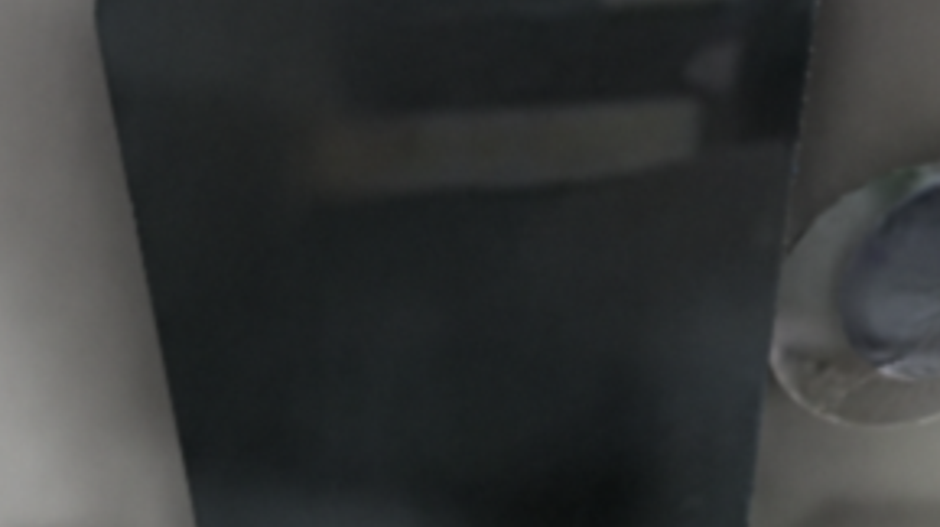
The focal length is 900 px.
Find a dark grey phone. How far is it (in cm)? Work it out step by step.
Position in the image: (505, 473)
Edge pixels: (175, 416), (767, 378)
Size in the image = √((767 − 175)² + (416 − 378)²) = 593 px
Real size ≈ 7.3 cm
Depth = focal length × real size / size in the image = 900 × 7.3 / 593 = 11.1 cm
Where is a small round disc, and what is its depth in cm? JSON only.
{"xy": [915, 343], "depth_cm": 10.3}
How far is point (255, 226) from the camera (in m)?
0.102
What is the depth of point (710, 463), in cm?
11.5
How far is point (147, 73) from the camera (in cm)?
9.5
